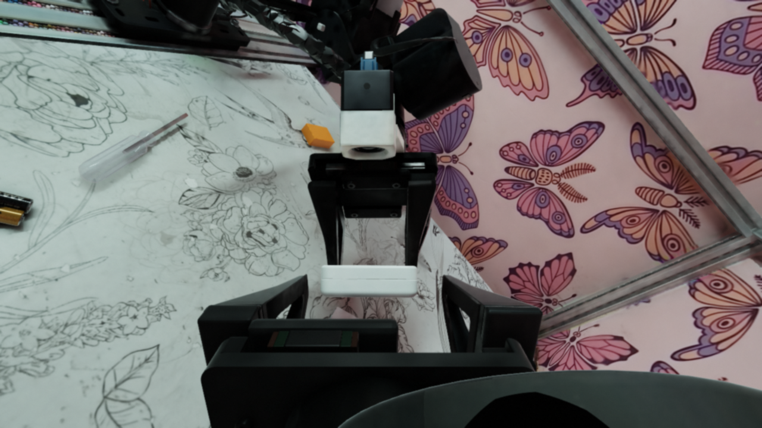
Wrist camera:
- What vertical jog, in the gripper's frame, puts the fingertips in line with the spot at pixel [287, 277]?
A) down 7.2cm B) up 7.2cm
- A
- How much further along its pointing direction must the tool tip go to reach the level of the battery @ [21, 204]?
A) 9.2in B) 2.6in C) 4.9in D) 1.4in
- D
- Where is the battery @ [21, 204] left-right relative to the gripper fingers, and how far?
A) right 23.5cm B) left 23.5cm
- B
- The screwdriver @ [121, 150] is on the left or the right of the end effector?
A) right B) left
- B
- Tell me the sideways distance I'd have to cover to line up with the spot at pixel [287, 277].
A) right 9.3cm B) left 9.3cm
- B
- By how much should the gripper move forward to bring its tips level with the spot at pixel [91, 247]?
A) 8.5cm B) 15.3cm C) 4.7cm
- C
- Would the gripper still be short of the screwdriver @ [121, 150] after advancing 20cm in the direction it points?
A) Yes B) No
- B
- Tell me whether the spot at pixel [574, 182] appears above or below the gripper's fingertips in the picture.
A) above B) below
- A
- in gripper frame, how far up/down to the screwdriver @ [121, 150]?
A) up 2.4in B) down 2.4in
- A
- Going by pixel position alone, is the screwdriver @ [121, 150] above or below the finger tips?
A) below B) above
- B
